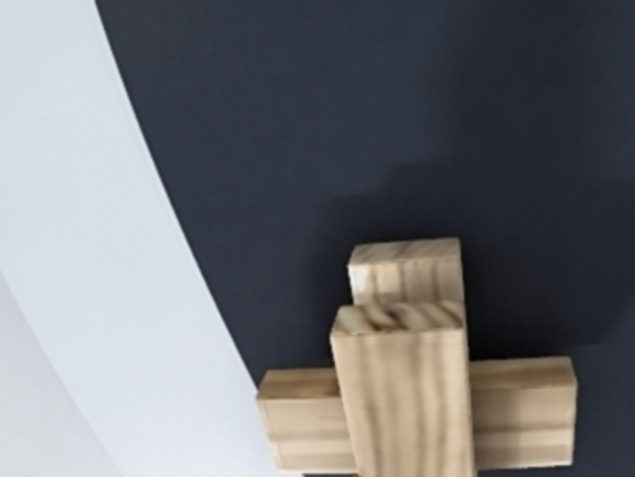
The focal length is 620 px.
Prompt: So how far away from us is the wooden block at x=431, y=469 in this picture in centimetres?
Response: approximately 11 cm

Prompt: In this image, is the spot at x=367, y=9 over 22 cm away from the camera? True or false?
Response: false

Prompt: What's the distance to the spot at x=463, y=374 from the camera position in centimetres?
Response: approximately 10 cm

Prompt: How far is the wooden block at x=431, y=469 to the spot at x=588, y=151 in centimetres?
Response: approximately 7 cm

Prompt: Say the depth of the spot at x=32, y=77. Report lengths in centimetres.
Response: approximately 13 cm

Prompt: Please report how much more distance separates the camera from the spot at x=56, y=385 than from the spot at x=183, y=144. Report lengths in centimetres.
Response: approximately 5 cm

